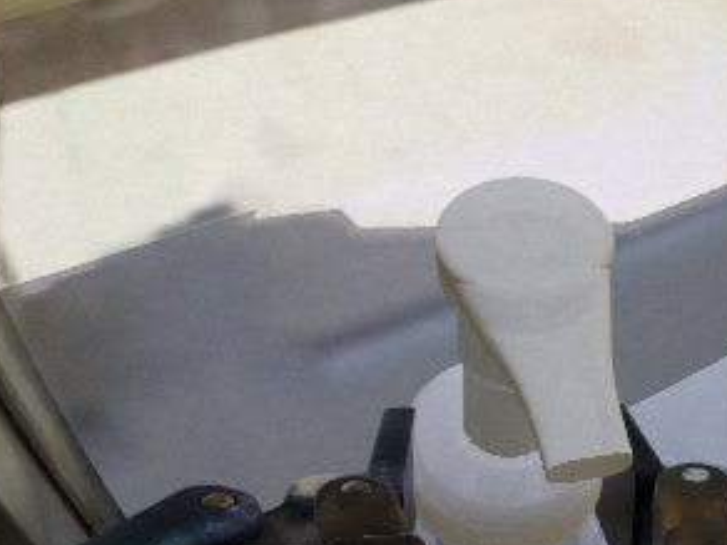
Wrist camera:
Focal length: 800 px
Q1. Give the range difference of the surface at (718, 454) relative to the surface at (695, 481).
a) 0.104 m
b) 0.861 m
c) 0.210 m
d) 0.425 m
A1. c

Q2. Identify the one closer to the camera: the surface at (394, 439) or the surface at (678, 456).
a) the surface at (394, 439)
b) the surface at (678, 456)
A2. a

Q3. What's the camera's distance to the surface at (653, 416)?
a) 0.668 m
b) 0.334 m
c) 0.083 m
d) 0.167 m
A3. b

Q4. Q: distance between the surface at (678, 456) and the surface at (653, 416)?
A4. 0.023 m

